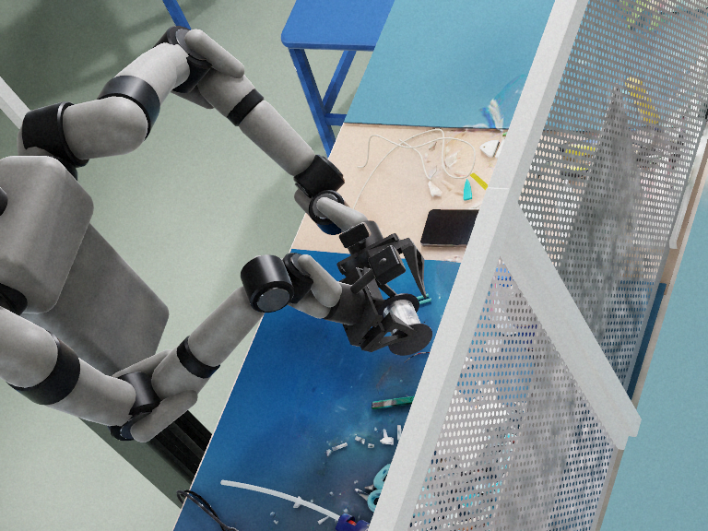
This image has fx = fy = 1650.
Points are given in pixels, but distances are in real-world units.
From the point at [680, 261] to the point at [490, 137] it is 0.43 meters.
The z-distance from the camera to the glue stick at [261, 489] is 2.53 meters.
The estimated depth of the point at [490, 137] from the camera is 2.75 meters.
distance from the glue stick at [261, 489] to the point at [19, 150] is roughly 0.63 meters
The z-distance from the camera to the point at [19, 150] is 2.33 meters.
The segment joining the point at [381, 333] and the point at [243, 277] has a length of 0.22 meters.
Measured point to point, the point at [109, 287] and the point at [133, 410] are 0.20 meters apart.
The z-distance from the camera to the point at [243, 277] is 2.29 meters.
